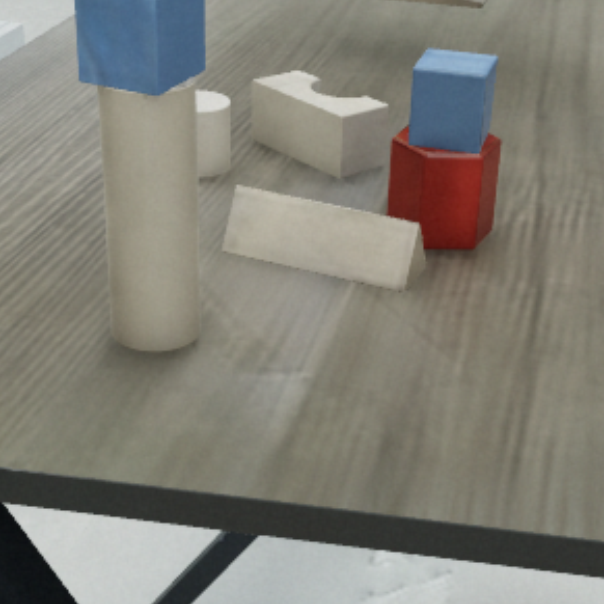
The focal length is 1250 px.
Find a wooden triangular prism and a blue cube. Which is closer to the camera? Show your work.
Wooden triangular prism: at (376, 237), depth ≈ 46.2 cm
Blue cube: at (148, 19), depth ≈ 35.5 cm
Comparison: 35.5 < 46.2
Closer: blue cube
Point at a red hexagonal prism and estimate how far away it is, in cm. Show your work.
Position in the image: (420, 175)
Edges: (388, 183), (495, 194)
Span in pixels = √((495 − 388)² + (194 − 183)²) = 108 px
Actual span ≈ 4.3 cm
Distance = focal length × actual span / span in pixels = 1250 × 4.3 / 108 = 49.8 cm
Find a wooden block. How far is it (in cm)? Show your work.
Position in the image: (310, 119)
Edges: (251, 98), (385, 150)
Span in pixels = √((385 − 251)² + (150 − 98)²) = 144 px
Actual span ≈ 6.9 cm
Distance = focal length × actual span / span in pixels = 1250 × 6.9 / 144 = 59.9 cm
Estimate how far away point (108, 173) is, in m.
0.384
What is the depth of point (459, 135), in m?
0.474
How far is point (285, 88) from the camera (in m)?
0.567
